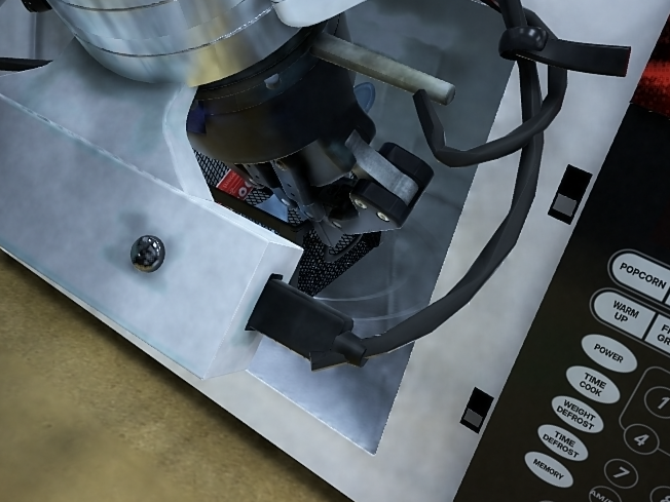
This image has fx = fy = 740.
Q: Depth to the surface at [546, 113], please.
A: About 0.187 meters.
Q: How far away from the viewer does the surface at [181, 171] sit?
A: About 0.195 meters.
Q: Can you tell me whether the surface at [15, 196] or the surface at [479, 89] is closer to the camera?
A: The surface at [15, 196].
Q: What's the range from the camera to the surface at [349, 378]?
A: About 0.394 meters.
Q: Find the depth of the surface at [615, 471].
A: About 0.246 meters.
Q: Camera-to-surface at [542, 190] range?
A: About 0.265 meters.
